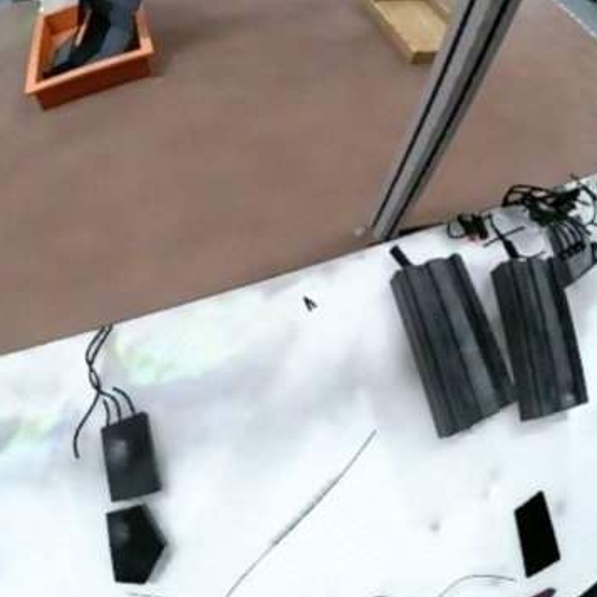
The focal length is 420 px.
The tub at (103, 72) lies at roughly 70.3 cm from the camera.
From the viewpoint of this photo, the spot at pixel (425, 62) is 82.5 cm away.
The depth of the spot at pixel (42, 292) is 58.3 cm.
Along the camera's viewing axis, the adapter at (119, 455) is 49.8 cm out.
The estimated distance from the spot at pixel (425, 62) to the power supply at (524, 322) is 64.0 cm.
